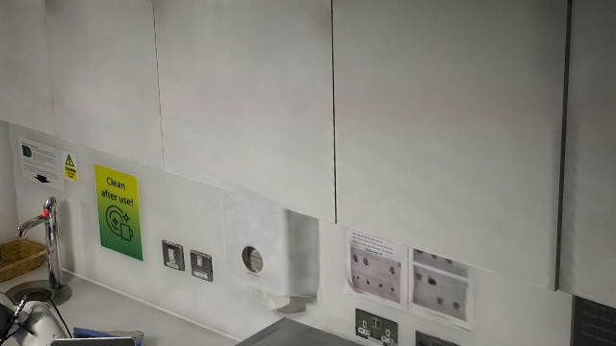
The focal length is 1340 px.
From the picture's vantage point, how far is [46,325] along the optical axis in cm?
320.0

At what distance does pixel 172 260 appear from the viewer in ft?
13.485

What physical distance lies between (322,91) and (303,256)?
0.679 metres

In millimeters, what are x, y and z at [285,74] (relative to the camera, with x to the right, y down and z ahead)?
(-54, -234, 3178)

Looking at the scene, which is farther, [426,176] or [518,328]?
[518,328]

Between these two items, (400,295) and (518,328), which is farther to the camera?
(400,295)

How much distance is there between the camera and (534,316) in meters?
3.256

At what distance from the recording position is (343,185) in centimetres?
315.6

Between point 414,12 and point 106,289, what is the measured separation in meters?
1.889

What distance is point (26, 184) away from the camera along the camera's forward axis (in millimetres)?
4528

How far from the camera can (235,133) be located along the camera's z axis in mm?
3352

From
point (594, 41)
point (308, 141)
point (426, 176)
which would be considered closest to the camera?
point (594, 41)

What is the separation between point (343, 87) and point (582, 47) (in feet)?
2.086

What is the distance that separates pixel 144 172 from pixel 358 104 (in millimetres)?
1216

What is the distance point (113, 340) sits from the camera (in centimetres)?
277.4

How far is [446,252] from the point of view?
3005 mm

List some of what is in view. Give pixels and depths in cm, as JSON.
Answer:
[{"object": "wall cupboard door", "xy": [234, 83], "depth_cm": 330.2}]

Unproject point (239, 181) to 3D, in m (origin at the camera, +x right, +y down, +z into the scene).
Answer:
(-0.174, 0.021, 3.394)
